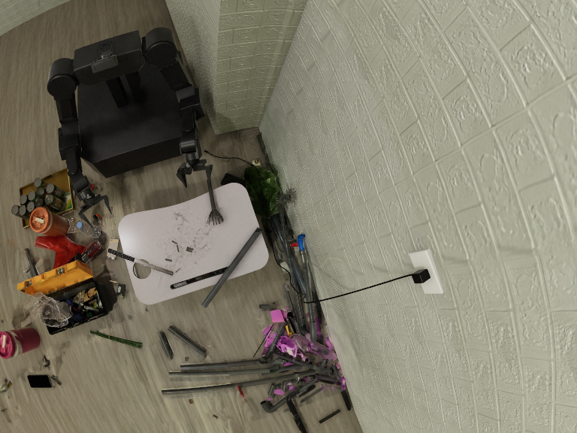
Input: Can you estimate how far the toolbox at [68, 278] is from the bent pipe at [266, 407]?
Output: 116 cm.
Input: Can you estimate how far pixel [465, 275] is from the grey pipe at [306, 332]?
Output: 103 cm.
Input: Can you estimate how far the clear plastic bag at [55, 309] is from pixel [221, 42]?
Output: 131 cm.
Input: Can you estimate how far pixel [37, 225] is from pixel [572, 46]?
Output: 180 cm.
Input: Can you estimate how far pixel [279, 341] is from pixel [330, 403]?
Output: 49 cm.
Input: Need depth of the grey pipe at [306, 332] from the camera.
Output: 141 cm.
